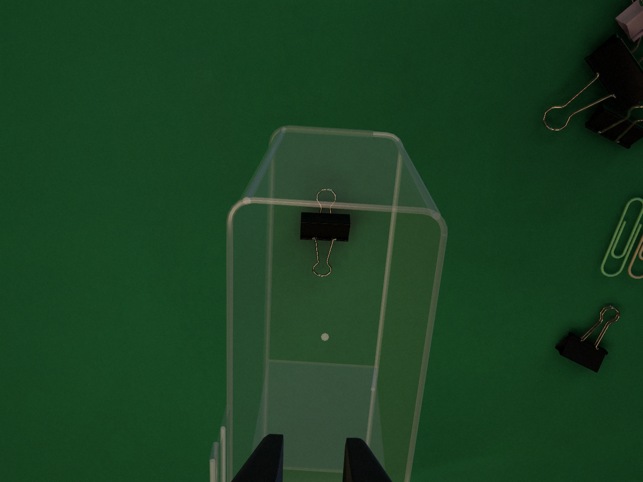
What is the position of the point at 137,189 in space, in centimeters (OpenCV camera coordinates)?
(-5.8, -1.6, 19.7)

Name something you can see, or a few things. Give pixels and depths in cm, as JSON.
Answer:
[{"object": "black binder clip", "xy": [588, 358], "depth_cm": 21.3}]

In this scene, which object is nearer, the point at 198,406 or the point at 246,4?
the point at 246,4

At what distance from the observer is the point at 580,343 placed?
212 millimetres

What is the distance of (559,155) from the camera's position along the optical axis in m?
0.190

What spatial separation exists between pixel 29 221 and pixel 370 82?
11.8 centimetres

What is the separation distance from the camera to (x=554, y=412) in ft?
0.749

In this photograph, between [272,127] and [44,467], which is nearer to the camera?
[272,127]

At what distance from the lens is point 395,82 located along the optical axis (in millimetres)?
182

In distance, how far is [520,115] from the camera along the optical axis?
18.5cm

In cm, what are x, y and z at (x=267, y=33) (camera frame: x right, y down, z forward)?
(-1.5, -5.9, 17.7)

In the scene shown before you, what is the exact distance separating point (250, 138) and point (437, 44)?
0.061 m

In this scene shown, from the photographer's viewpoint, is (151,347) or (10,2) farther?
(151,347)

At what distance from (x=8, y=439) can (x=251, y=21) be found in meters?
0.182

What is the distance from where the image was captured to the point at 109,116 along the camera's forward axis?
0.616 feet

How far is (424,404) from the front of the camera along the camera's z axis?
228 mm

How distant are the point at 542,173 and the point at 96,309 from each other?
6.06 inches

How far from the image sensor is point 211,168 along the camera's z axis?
0.636 ft
